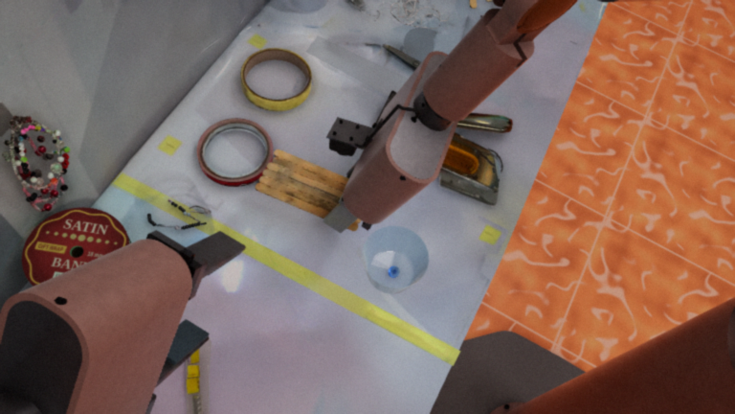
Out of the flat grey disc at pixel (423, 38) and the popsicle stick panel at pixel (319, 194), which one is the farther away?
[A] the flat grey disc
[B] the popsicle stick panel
[A] the flat grey disc
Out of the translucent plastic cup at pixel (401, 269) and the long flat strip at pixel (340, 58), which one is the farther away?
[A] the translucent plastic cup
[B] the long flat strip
[B] the long flat strip
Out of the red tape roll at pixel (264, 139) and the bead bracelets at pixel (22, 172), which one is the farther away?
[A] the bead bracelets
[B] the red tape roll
[B] the red tape roll
